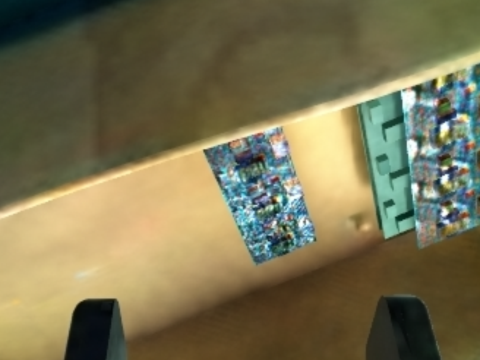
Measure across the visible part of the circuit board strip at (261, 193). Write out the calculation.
Real span ~ 3.0 cm
Opposite edges: (229, 208), (297, 178)
Span in pixels = sqrt((297 - 229)**2 + (208 - 178)**2) = 74 px
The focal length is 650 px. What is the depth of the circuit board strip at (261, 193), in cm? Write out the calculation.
Distance from the camera = focal length * real span / span in pixels = 650 * 3.0 / 74 = 26.4 cm
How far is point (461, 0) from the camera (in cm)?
14.6
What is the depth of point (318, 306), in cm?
30.8
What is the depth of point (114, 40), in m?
0.170
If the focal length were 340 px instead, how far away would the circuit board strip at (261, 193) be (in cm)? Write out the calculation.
Distance from the camera = focal length * real span / span in pixels = 340 * 3.0 / 74 = 13.8 cm
